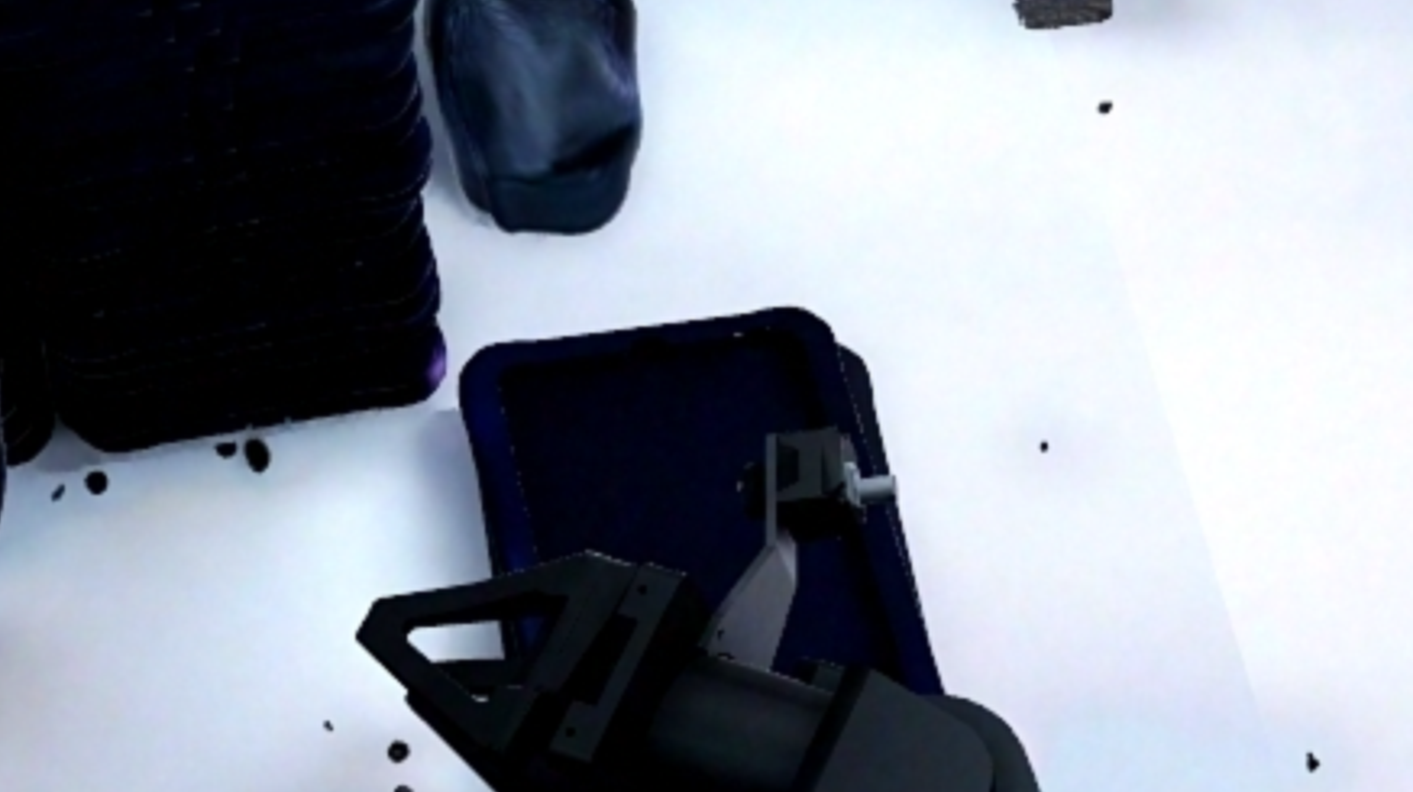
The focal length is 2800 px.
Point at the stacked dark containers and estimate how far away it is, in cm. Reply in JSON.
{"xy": [202, 302], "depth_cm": 102.4}
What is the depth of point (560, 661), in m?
0.768
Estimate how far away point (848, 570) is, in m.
1.042
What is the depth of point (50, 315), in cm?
101.3
